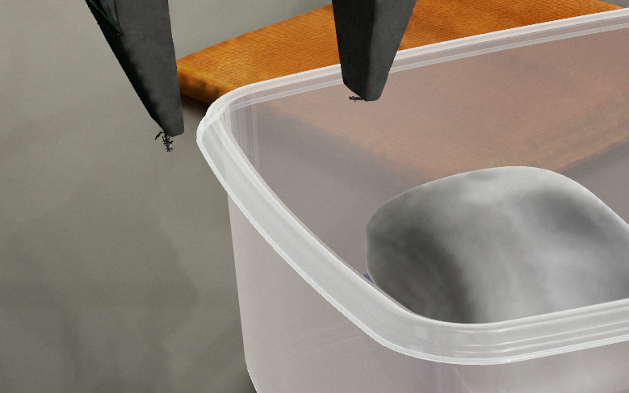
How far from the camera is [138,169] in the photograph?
2.204ft

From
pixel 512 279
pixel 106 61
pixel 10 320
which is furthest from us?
pixel 106 61

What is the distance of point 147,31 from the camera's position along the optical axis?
0.425m

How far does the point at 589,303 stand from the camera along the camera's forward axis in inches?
19.05

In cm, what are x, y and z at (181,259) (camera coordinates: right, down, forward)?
(-3.9, 1.8, 61.3)

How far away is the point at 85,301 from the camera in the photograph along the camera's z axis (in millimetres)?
592

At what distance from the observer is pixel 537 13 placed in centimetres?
76.4

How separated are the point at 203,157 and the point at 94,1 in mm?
243

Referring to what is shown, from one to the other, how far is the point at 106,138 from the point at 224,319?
13.5 cm

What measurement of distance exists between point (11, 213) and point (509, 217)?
19.9 centimetres

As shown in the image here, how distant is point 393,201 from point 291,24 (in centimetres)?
23.7

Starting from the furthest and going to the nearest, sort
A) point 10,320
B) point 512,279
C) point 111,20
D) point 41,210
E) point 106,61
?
point 106,61 → point 41,210 → point 10,320 → point 512,279 → point 111,20

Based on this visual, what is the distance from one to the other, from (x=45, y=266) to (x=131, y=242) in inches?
1.09

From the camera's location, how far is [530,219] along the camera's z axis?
50.3 centimetres

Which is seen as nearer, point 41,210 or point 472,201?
point 472,201

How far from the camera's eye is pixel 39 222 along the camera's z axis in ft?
2.097

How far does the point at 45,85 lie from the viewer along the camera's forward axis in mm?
739

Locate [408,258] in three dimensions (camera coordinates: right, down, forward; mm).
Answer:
(23, 15, 512)

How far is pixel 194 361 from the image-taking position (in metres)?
0.558

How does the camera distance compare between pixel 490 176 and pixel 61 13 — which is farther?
pixel 61 13

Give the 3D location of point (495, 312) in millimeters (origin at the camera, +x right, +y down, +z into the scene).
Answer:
(42, 27, 484)

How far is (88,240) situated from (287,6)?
0.203 m

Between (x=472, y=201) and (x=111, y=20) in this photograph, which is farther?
(x=472, y=201)
